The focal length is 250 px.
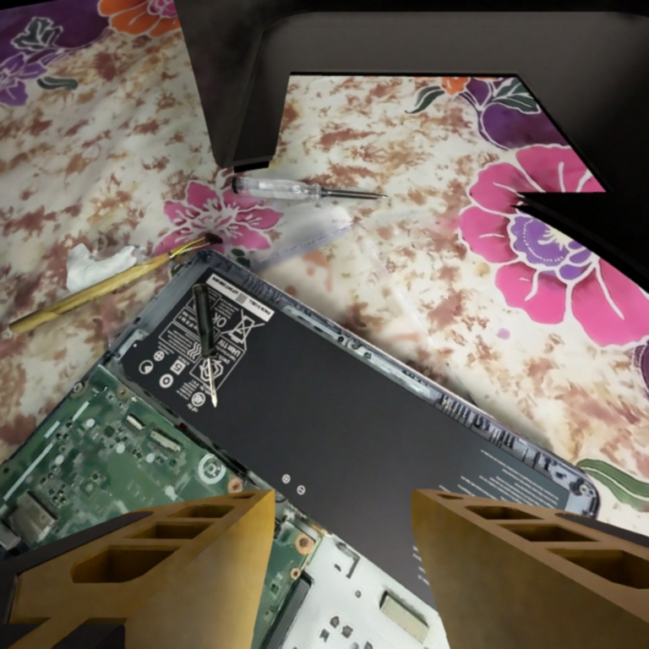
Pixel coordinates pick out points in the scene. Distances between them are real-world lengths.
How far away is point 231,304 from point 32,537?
16.0 centimetres

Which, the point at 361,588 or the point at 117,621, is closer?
the point at 117,621

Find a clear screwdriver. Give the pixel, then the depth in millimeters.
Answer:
(304,189), 215 millimeters

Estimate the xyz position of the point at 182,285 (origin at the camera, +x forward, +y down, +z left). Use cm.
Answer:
(18.5, -2.9, 10.5)

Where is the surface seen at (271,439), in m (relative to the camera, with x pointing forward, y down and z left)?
(0.144, 0.067, 0.030)

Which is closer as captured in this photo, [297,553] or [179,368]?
[297,553]

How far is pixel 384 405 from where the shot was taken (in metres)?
0.149

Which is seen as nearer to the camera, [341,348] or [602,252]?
[602,252]

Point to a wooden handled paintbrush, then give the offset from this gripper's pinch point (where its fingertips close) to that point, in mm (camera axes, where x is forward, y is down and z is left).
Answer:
(209, 237), offset (135, -131, 103)

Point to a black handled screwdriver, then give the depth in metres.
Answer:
(201, 305), 0.160 metres

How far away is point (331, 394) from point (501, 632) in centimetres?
11.4

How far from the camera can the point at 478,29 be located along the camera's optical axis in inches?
0.94

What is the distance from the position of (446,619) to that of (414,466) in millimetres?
86

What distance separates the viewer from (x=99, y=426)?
14.9 centimetres

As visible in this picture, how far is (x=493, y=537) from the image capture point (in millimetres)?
42

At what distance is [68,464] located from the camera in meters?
0.144

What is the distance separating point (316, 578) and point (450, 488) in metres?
0.086

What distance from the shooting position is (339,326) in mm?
170

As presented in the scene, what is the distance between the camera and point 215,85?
14mm

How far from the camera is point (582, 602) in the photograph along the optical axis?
28mm
